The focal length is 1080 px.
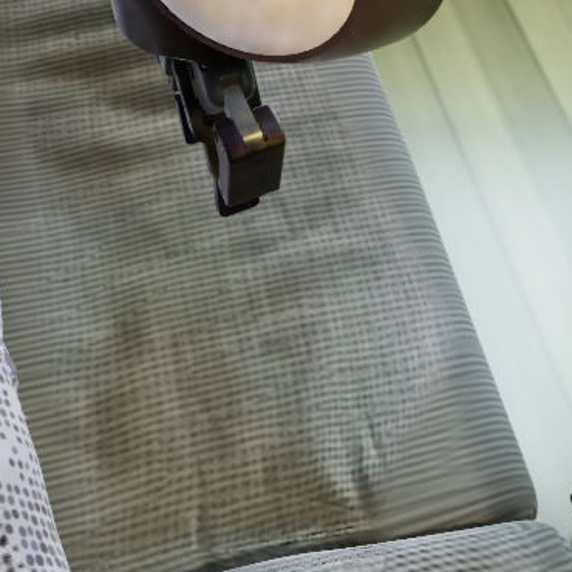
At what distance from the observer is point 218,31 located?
281 mm

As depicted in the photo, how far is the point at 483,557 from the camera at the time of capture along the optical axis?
0.624m

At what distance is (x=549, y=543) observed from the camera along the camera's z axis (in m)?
0.633

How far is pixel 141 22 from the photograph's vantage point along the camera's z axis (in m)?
0.443
